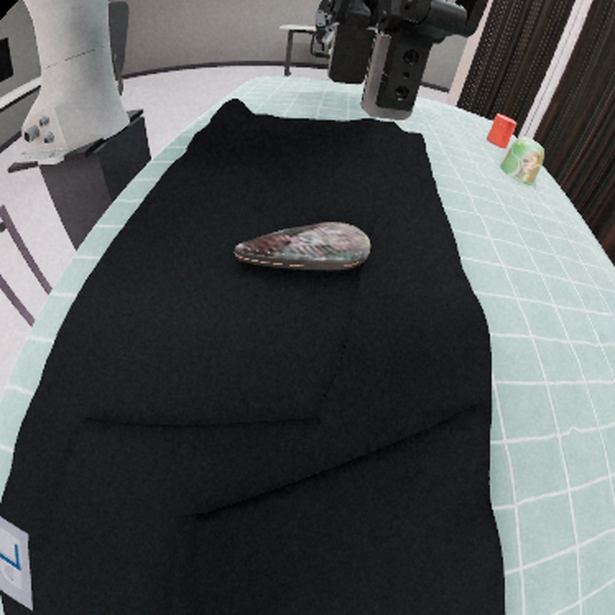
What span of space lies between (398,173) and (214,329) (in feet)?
0.817

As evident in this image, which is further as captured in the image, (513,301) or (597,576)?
(513,301)

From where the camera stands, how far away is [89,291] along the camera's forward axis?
0.614 ft

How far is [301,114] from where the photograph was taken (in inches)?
16.60

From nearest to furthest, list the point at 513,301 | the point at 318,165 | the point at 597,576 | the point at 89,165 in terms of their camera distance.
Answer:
the point at 597,576 → the point at 513,301 → the point at 318,165 → the point at 89,165

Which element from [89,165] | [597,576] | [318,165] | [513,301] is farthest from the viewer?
[89,165]

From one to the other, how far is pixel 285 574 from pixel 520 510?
4.94 inches

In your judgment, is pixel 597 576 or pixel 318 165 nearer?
pixel 597 576

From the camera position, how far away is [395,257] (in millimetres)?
221

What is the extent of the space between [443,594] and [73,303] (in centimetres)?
26.6

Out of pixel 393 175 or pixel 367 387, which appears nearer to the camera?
pixel 367 387

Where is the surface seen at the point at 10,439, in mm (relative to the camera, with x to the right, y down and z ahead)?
(-184, 74, 123)

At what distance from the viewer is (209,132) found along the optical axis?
1.114 feet

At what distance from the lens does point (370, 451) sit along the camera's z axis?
13.6 centimetres

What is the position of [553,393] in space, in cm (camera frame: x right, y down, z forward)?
(16.3, 5.7, 16.2)

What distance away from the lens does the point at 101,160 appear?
0.363 m

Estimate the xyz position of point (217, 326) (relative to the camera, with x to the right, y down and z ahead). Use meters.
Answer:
(-0.052, 0.010, 0.178)

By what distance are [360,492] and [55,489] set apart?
0.510 feet

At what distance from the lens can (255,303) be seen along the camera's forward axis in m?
0.190

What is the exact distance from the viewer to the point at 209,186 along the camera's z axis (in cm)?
27.0

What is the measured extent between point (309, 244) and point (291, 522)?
0.158 metres

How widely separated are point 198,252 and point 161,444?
132mm

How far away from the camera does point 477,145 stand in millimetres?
432
